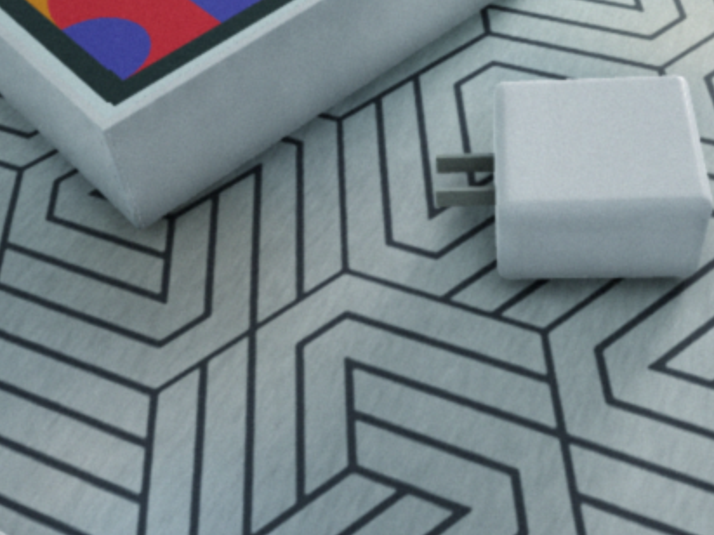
1. How far away from the viewer does the spot at (x=294, y=308) sit?
a: 48.7 cm
b: 28.8 cm
b
2. Which has more distance from the camera: the spot at (x=428, y=61) or the white charger at (x=577, y=181)?
a: the white charger at (x=577, y=181)
b: the spot at (x=428, y=61)
b
3. Report the point-to-point distance between the spot at (x=629, y=483) and the white charger at (x=577, y=181).
a: 3.9 cm
b: 2.1 cm
c: 14.1 cm
d: 7.4 cm
d
4. Looking at this photo, what's the depth of the spot at (x=480, y=169)?
a: 29.6 cm
b: 51.7 cm
a
5. Let me know the depth of the spot at (x=629, y=483).
a: 42.6 cm
b: 14.3 cm
c: 24.7 cm
c
6. What distance separates the spot at (x=204, y=464) from the camera?
a: 18.3 cm
b: 26.0 cm
b
7. Estimate the distance between the camera and the spot at (x=544, y=30).
a: 18.0 cm
b: 68.6 cm
c: 9.2 cm
d: 35.2 cm
d
8. Give me the range from the camera to the spot at (x=325, y=75).
a: 57.5 cm
b: 32.6 cm
b
